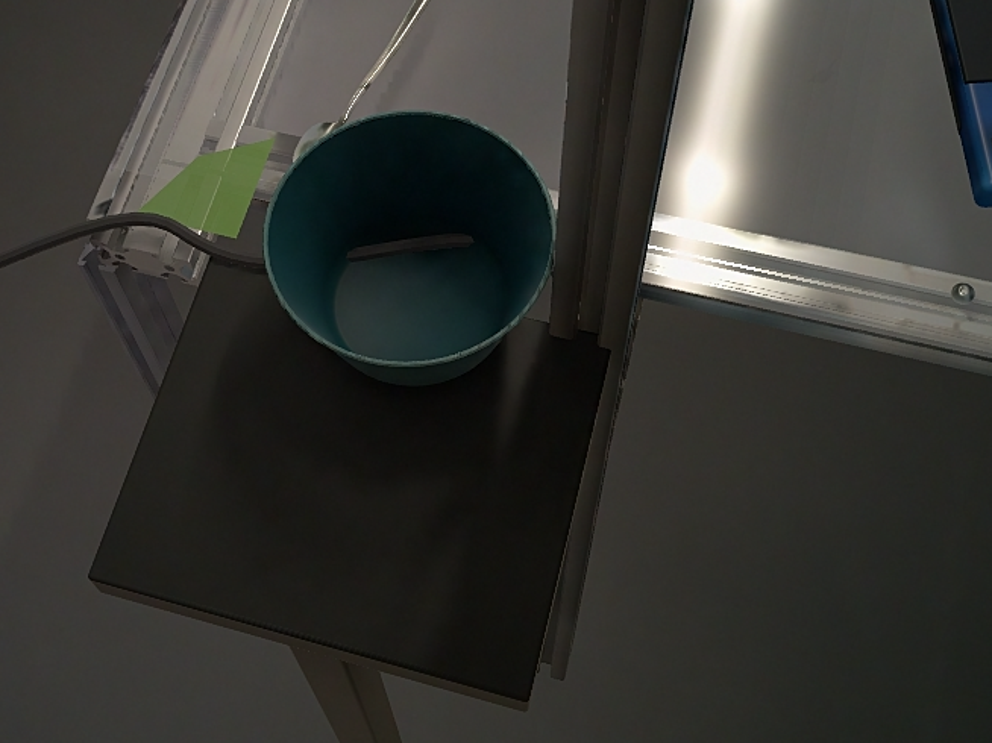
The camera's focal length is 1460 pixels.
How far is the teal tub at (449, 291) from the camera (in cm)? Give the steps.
Physical size ~ 13.6 cm
Edges: (316, 339), (503, 137)
Apparent size = sqrt((503 - 316)**2 + (339 - 137)**2) = 275 px
Depth = focal length * physical size / apparent size = 1460 * 13.6 / 275 = 72.2 cm
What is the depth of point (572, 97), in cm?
56.1
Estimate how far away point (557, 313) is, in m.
0.725
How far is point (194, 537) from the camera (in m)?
0.715
